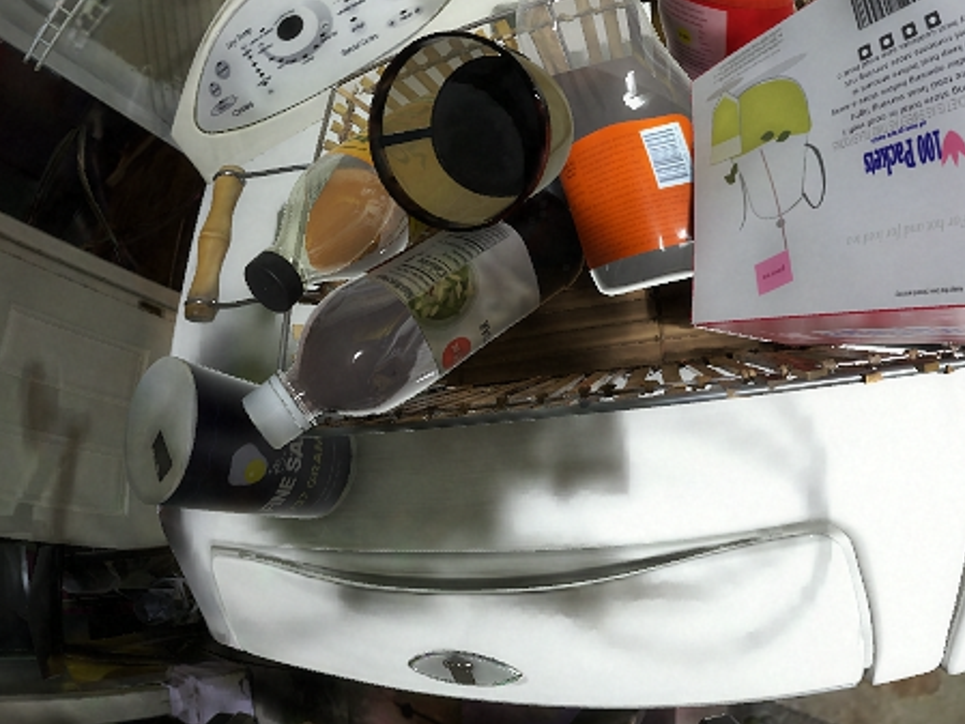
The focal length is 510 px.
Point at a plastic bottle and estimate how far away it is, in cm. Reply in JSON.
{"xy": [407, 351], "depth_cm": 22.4}
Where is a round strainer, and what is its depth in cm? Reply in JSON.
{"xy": [497, 147], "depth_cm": 24.1}
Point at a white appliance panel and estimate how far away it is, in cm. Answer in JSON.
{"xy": [796, 604], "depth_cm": 23.5}
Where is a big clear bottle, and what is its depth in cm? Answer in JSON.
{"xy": [620, 106], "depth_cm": 20.9}
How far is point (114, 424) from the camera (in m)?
1.347
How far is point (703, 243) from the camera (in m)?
0.196
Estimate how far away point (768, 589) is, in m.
0.239
